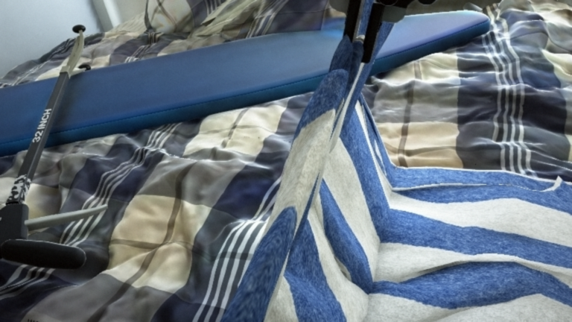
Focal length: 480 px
Of the pair pixel (269, 132) and pixel (335, 31), the one farther out is pixel (335, 31).
In the comparison between pixel (109, 13) and pixel (33, 249), the closer to the camera is pixel (33, 249).
The distance between the camera and pixel (473, 50) comes out to 0.98 m.
The 3D distance between pixel (269, 132) and pixel (348, 219) comes to 0.37 m.
The 3D distance between pixel (109, 13) and pixel (335, 31) comes to 0.99 m.
Pixel (348, 219) lies at roughly 0.46 m from the camera.
